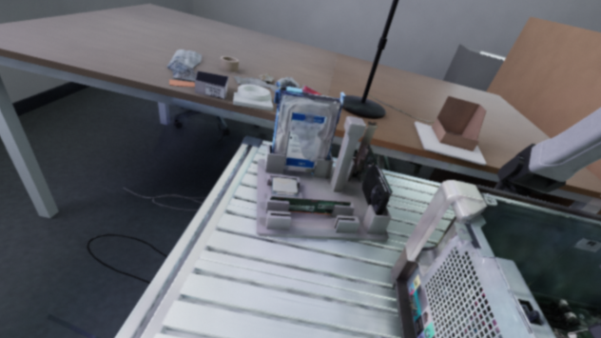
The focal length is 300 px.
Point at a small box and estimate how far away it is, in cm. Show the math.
Position in the image: (217, 83)
Opposite edges: (195, 82), (227, 88)
Size in the image = √((227 - 195)² + (88 - 82)²) = 33 px
Actual size ≈ 10.3 cm
Distance from the camera = focal length × actual size / size in the image = 300 × 10.3 / 33 = 93.6 cm
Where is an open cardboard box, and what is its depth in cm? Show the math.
Position in the image: (451, 127)
Opposite edges: (436, 117), (480, 128)
Size in the image = √((480 - 436)² + (128 - 117)²) = 45 px
Actual size ≈ 16.5 cm
Distance from the camera = focal length × actual size / size in the image = 300 × 16.5 / 45 = 110.0 cm
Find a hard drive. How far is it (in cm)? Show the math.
Position in the image: (313, 123)
Opposite edges: (297, 171), (309, 93)
Size in the image = √((309 - 297)² + (171 - 93)²) = 79 px
Actual size ≈ 14.7 cm
Distance from the camera = focal length × actual size / size in the image = 300 × 14.7 / 79 = 55.8 cm
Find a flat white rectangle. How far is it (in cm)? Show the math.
Position in the image: (428, 134)
Opposite edges: (417, 133), (486, 162)
Size in the image = √((486 - 417)² + (162 - 133)²) = 75 px
Actual size ≈ 26.0 cm
Distance from the camera = focal length × actual size / size in the image = 300 × 26.0 / 75 = 104.0 cm
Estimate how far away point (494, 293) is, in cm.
24.1
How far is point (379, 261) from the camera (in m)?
0.463
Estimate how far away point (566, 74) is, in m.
1.556
